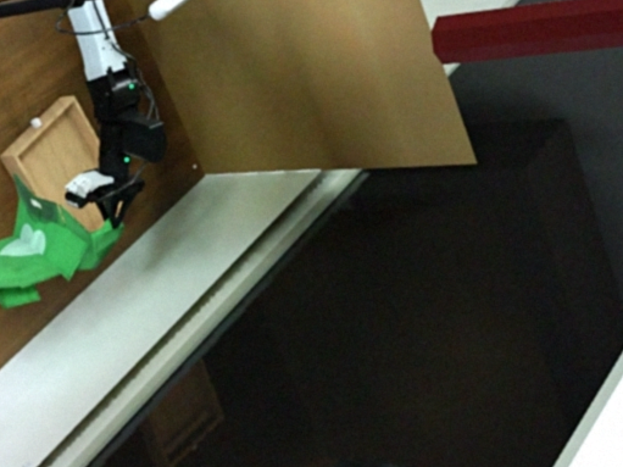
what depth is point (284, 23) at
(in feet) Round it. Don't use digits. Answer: Ten feet.
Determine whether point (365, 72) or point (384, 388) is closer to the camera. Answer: Point (384, 388).
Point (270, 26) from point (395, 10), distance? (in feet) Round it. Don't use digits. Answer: One foot.
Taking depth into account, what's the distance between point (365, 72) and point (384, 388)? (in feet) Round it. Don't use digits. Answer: Three feet.
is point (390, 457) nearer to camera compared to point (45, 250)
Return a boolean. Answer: True
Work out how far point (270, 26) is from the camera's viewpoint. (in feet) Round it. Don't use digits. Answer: Ten feet.
